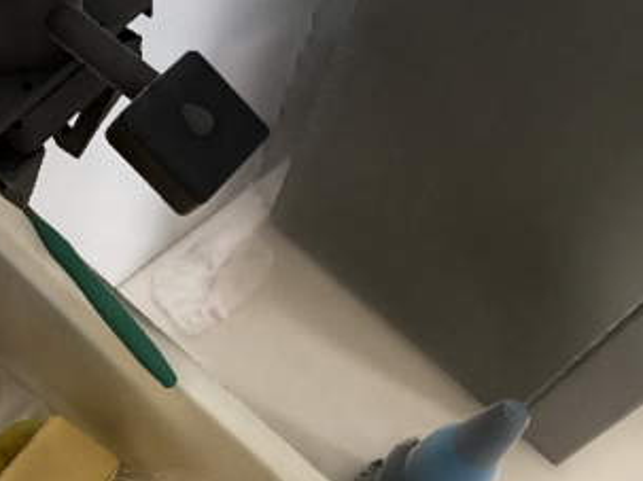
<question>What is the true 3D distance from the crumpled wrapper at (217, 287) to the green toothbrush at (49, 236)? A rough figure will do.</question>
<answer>1.1 m.</answer>
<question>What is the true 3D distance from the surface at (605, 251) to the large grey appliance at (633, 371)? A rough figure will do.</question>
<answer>0.2 m.</answer>
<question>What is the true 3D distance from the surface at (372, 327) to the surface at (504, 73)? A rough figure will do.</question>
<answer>0.6 m.</answer>
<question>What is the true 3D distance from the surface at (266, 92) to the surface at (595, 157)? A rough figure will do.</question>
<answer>0.5 m.</answer>
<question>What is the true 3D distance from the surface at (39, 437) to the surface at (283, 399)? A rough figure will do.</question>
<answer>1.0 m.</answer>
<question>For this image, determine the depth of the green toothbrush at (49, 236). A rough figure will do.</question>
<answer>0.4 m.</answer>
